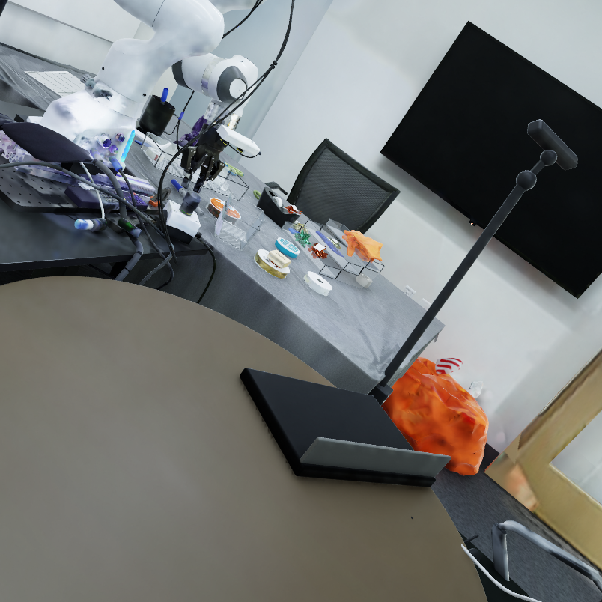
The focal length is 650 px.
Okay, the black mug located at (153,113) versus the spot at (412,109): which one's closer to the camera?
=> The black mug located at (153,113)
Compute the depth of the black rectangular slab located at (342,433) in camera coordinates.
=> 1.15m
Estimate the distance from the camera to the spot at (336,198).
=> 3.12m
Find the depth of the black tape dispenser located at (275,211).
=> 2.11m
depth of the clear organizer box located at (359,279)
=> 2.02m
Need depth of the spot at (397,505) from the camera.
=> 1.11m
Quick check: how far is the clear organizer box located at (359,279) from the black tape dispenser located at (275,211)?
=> 0.35m
